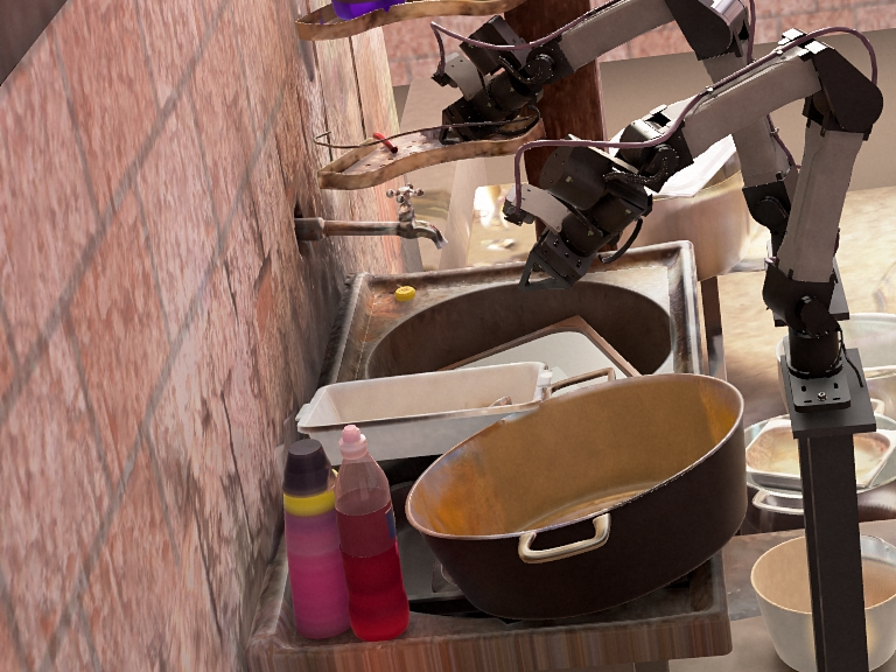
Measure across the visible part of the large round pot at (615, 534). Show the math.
Actual size ≈ 39.1 cm
Edge pixels: (455, 582), (744, 399)
Size in pixels = sqrt((744 - 455)^2 + (582 - 399)^2) = 342 px
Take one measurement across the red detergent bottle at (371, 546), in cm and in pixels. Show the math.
Actual size ≈ 6.3 cm
Edge pixels: (340, 552), (397, 542)
Size in pixels = sqrt((397 - 340)^2 + (552 - 542)^2) = 58 px
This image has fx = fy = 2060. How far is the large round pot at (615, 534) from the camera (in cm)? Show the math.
Distance = focal length * actual size / size in pixels = 2060 * 39.1 / 342 = 235.5 cm
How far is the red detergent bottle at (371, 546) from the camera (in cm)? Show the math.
Distance = focal length * actual size / size in pixels = 2060 * 6.3 / 58 = 223.8 cm
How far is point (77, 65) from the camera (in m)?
1.851
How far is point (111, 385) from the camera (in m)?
1.855
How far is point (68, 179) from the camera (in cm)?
178.8
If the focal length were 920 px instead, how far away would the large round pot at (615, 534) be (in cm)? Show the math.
Distance = focal length * actual size / size in pixels = 920 * 39.1 / 342 = 105.2 cm
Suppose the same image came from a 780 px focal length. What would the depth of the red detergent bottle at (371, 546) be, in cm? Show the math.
Distance = focal length * actual size / size in pixels = 780 * 6.3 / 58 = 84.7 cm
